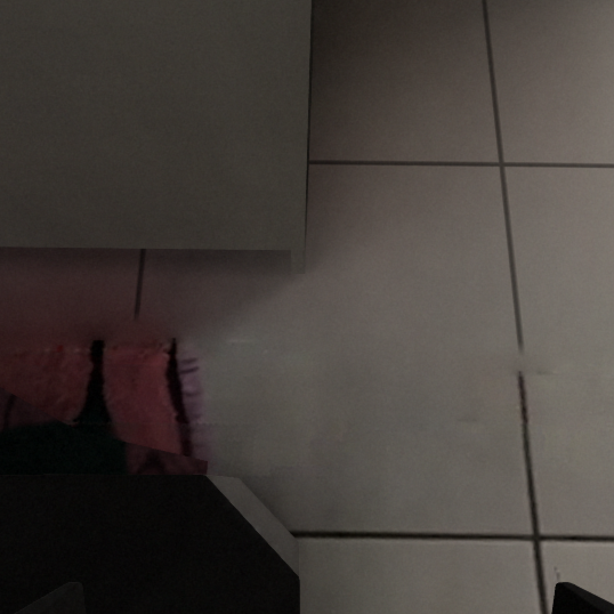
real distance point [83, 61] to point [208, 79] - 6.8 cm
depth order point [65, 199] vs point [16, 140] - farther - point [65, 199]
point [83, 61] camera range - 29.4 cm
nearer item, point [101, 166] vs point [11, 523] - point [11, 523]
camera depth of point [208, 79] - 30.7 cm
